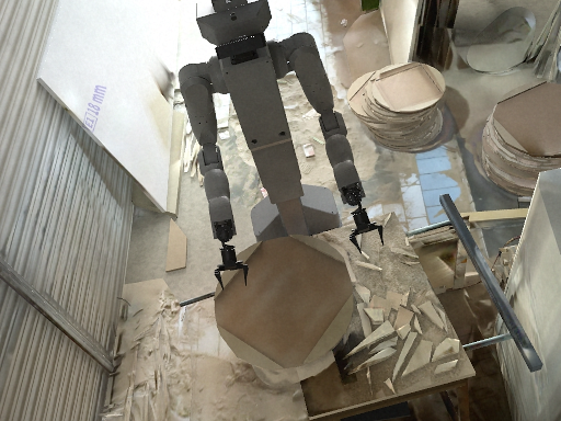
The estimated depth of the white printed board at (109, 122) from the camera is 358 cm.
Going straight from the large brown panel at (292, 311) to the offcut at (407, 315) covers 46 cm.
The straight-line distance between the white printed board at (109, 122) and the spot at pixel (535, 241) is 248 cm.
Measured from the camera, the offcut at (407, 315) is 236 cm away.
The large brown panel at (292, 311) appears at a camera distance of 246 cm.
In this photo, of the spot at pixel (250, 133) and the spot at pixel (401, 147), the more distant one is the spot at pixel (401, 147).
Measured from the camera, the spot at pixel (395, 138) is 387 cm away.
